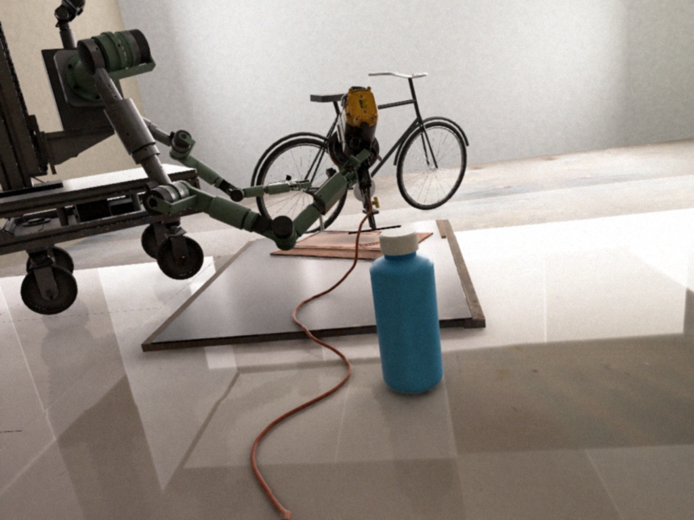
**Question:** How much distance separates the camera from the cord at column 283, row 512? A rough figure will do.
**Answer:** Roughly 65 centimetres from the viewpoint.

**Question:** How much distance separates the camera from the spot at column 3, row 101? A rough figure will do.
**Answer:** Roughly 150 centimetres from the viewpoint.

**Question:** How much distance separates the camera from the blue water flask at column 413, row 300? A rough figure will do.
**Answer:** Roughly 86 centimetres from the viewpoint.

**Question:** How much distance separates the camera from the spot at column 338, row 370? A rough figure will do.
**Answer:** Roughly 103 centimetres from the viewpoint.

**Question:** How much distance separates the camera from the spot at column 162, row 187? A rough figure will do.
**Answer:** Roughly 127 centimetres from the viewpoint.

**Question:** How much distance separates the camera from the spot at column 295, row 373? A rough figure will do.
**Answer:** Roughly 104 centimetres from the viewpoint.

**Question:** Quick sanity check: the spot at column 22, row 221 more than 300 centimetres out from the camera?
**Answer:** No

